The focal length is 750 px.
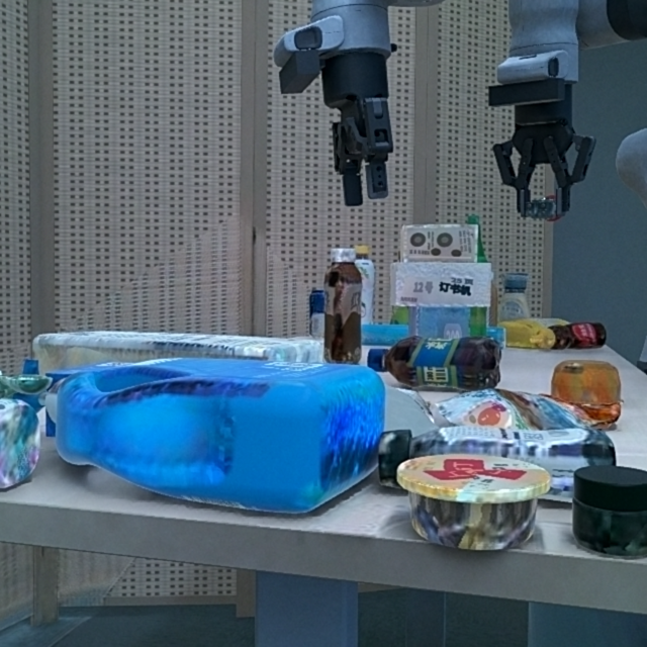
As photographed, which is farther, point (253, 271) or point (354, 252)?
point (253, 271)

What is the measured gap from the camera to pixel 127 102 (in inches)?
74.18

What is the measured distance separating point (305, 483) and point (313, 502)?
13 millimetres

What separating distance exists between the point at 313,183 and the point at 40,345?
1260 millimetres

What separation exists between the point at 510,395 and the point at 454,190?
1524mm

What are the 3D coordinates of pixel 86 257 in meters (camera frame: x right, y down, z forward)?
(-0.601, -0.168, 1.895)

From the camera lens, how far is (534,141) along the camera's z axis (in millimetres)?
1005

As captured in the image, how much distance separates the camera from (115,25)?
1873 millimetres

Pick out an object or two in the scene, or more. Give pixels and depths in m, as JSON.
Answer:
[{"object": "blue detergent bottle", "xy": [248, 429], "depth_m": 0.400}, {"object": "brown drink bottle", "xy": [347, 313], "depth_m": 1.165}, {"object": "white box", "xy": [409, 277], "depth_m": 0.988}, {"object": "cola bottle", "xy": [448, 370], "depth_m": 0.868}]

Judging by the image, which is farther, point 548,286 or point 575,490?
point 548,286

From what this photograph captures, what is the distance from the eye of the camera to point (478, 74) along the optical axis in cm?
209.6

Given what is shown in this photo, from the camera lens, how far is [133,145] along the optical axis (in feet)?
6.203

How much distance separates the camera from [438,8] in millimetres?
2021

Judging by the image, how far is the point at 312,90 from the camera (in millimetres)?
1945

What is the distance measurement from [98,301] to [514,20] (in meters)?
1.286

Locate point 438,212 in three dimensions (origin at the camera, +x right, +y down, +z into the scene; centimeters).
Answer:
(31.6, -30.5, 205.8)

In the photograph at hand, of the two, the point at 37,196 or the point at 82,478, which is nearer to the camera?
the point at 82,478

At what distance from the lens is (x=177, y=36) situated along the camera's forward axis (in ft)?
6.188
